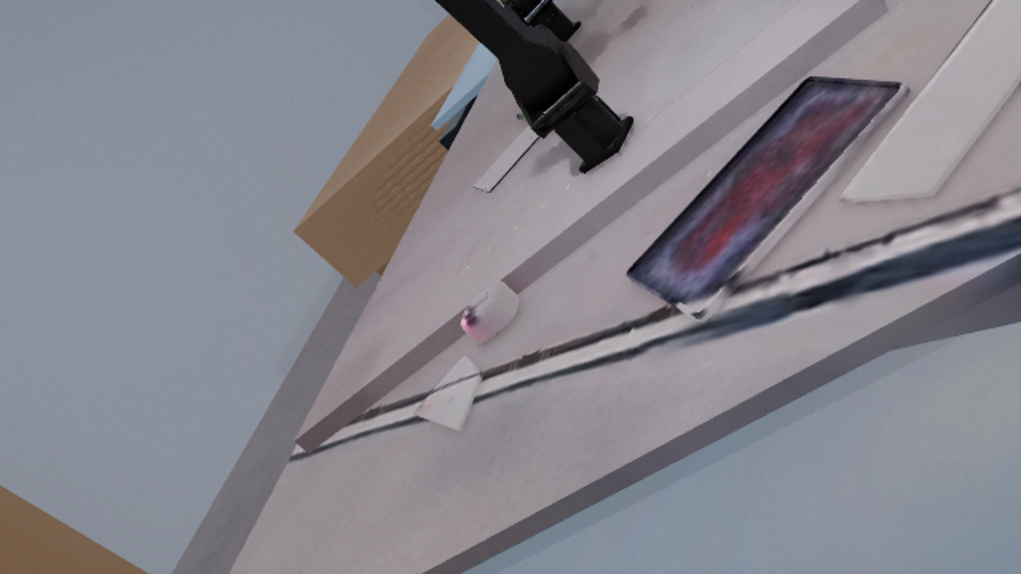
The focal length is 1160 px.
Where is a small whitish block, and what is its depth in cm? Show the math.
Location: (500, 311)
Edge pixels: (467, 334), (511, 290)
Size in pixels = √((511 − 467)² + (334 − 290)²) = 62 px
Physical size ≈ 6.9 cm
Distance from the camera = focal length × physical size ÷ size in pixels = 1160 × 6.9 ÷ 62 = 129.1 cm
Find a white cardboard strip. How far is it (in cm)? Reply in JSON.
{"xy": [945, 114], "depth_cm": 83.6}
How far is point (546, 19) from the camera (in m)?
2.01
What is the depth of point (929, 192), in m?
0.77
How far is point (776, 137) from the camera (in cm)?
104.3
